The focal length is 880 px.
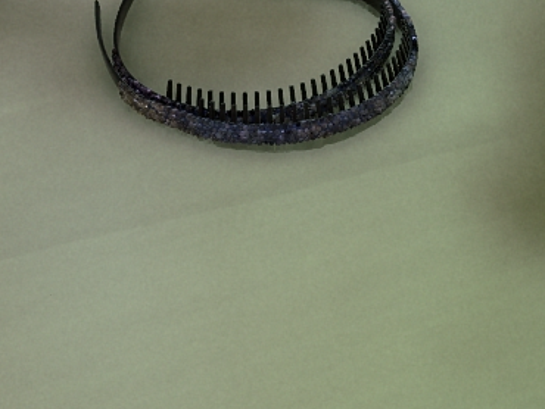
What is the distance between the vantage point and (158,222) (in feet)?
1.154

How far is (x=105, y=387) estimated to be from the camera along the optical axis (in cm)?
29.6

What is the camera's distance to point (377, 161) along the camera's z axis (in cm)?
36.8

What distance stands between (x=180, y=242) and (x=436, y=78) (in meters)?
0.147

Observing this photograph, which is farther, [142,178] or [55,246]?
[142,178]

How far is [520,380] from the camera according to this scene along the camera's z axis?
285mm

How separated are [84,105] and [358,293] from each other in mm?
172

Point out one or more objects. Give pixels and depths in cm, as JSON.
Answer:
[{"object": "blue glitter headband", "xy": [251, 137], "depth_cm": 37.5}]

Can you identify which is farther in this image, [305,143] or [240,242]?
[305,143]

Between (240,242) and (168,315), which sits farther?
(240,242)

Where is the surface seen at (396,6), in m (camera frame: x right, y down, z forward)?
(0.061, -0.097, 0.434)

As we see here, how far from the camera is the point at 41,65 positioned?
0.441 m

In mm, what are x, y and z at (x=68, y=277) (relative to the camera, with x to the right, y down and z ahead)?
(-78, 28, 334)

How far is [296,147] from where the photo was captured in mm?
378

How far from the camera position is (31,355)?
309mm

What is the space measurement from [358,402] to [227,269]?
7.5cm

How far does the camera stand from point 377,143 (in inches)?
14.81

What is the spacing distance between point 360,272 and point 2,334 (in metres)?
0.132
